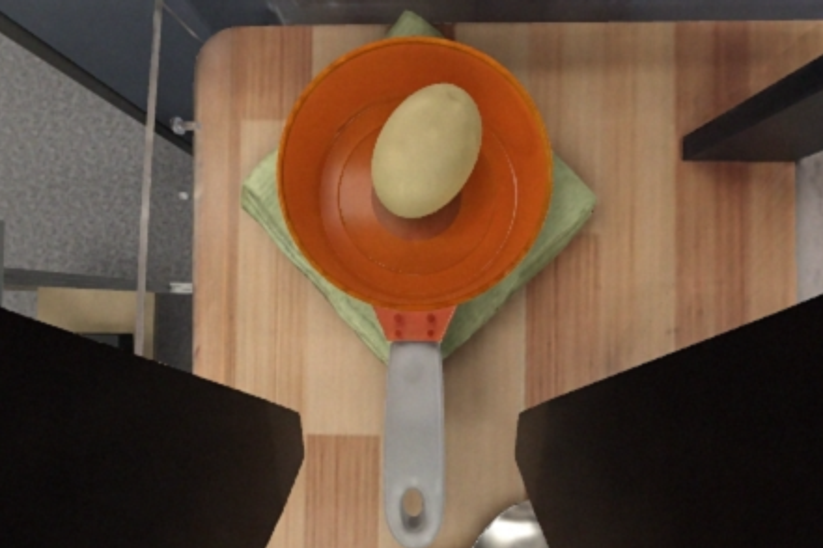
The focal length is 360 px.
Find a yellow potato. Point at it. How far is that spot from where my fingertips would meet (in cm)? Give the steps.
Where the fingertips would meet: pixel (409, 433), depth ≈ 7.8 cm
Yellow potato: pixel (424, 142), depth ≈ 11.0 cm
Forward = object depth − fingertip depth = 11.0 − 7.8 = 3.2 cm
Right of the fingertips ≈ 0.4 cm
Down from the fingertips ≈ -7.6 cm
Straight-line distance = √(forward² + right² + down²) = √(3.2² + 0.4² + (-7.6)²) = 8.3 cm
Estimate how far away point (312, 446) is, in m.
0.15
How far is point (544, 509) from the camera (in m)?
0.06
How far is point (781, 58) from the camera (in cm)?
14.9
